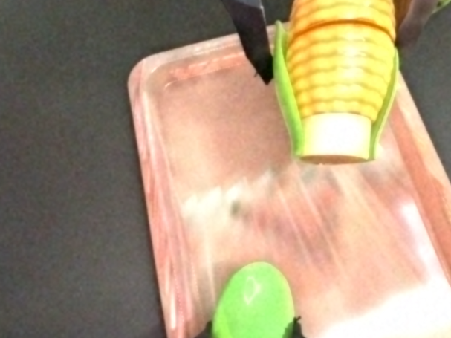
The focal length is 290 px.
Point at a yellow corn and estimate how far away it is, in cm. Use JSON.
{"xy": [319, 99], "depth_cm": 9.5}
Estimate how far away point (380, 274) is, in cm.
14.5
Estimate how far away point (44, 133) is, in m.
0.172
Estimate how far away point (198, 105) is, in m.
0.172
